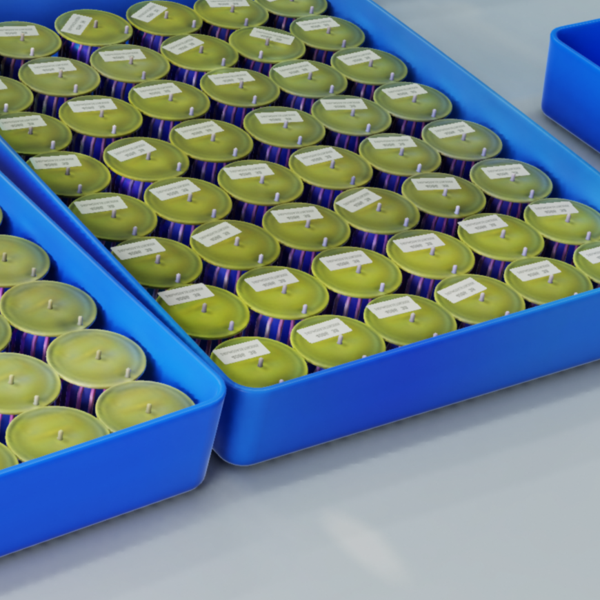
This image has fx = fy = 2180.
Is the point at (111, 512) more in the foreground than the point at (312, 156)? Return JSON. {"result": true}
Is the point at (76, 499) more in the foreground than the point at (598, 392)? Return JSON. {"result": true}
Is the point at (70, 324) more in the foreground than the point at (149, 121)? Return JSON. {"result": true}
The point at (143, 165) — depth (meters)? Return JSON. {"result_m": 0.898}
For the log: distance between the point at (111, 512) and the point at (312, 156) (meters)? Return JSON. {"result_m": 0.233}
